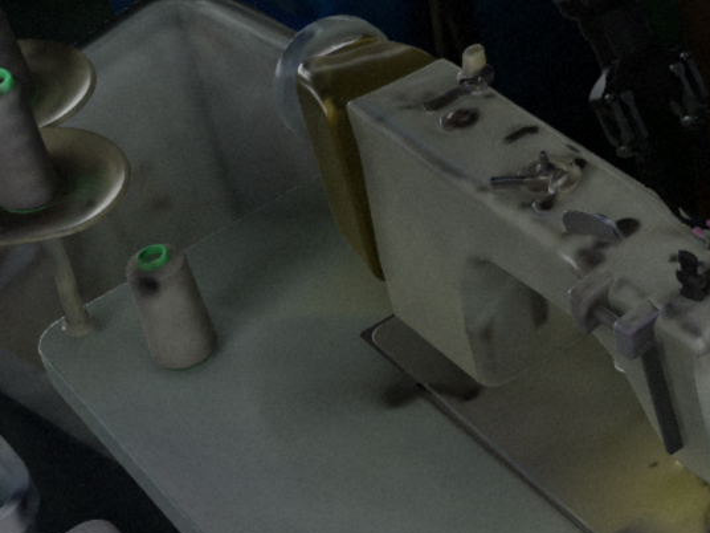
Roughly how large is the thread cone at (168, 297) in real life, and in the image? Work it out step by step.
True size ≈ 11.5 cm
Edges: (151, 245), (192, 368)
Size in pixels = √((192 - 151)² + (368 - 245)²) = 130 px
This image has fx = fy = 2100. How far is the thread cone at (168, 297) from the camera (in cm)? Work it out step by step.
Distance = focal length · true size / size in pixels = 2100 · 11.5 / 130 = 185.8 cm
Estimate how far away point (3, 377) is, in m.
2.15
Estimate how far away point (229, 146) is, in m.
2.81
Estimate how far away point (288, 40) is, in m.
2.58
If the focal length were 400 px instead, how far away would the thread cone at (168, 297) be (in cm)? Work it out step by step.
Distance = focal length · true size / size in pixels = 400 · 11.5 / 130 = 35.4 cm
